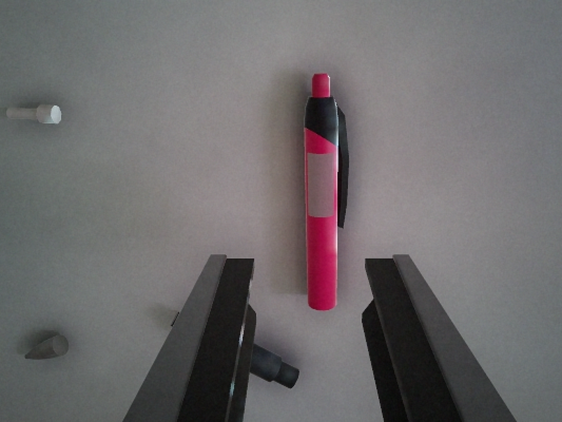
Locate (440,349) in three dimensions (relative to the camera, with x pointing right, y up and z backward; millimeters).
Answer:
(30, -26, -89)

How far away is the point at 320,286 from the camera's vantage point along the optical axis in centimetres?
17.0

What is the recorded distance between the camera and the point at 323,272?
0.17 meters

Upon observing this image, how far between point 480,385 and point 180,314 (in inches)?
2.35

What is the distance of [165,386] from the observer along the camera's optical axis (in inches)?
3.19

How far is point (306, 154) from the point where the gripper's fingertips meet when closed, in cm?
4.8

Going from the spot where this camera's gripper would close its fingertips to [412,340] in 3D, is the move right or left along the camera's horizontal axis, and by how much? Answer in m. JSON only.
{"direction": "right", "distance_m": 0.018}

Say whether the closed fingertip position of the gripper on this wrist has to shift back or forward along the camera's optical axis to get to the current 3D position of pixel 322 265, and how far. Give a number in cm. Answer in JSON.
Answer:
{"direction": "forward", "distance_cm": 3.7}

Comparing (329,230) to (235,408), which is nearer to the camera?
(235,408)

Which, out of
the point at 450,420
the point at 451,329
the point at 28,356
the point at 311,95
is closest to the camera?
the point at 450,420

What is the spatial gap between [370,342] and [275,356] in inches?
3.05

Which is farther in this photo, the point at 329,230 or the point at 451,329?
the point at 329,230

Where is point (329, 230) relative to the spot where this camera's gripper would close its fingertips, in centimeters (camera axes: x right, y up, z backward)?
(0.9, 1.5, -3.2)

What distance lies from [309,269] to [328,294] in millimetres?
12

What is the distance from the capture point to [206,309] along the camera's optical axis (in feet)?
0.34

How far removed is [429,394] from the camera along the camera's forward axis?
7.9 centimetres

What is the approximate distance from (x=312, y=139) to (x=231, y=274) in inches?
2.18

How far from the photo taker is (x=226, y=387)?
3.22 inches

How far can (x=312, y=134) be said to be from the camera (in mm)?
151

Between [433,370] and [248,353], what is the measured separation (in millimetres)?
48

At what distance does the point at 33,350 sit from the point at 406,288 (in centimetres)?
15.4

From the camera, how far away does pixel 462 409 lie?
7.5cm

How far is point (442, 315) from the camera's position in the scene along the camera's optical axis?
0.325 feet

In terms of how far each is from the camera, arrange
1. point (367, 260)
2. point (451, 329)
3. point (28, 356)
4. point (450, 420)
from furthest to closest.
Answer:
point (28, 356), point (367, 260), point (451, 329), point (450, 420)

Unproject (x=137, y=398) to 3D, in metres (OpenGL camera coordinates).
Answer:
(-0.024, -0.031, -0.079)

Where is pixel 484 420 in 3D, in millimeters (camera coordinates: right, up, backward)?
(32, -32, -73)

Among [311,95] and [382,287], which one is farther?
[311,95]
